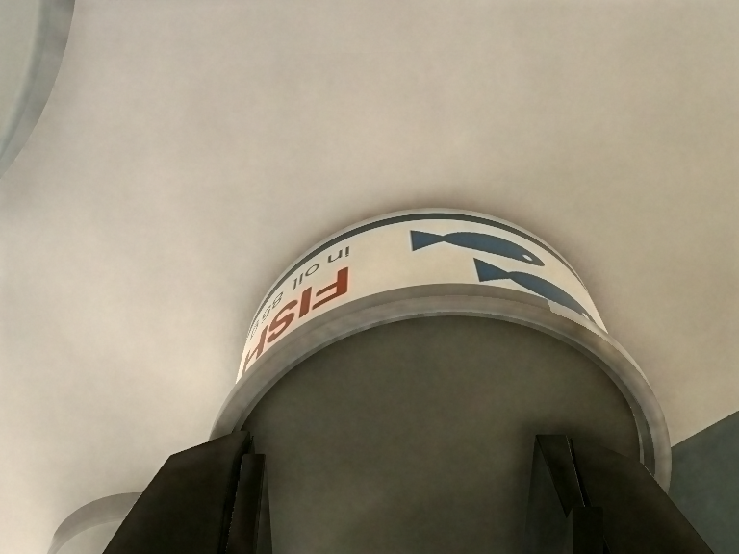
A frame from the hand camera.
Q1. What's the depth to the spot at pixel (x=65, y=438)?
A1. 15cm.

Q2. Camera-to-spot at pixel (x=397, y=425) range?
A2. 12cm.

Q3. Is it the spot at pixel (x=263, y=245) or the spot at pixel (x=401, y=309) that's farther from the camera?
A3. The spot at pixel (x=263, y=245).

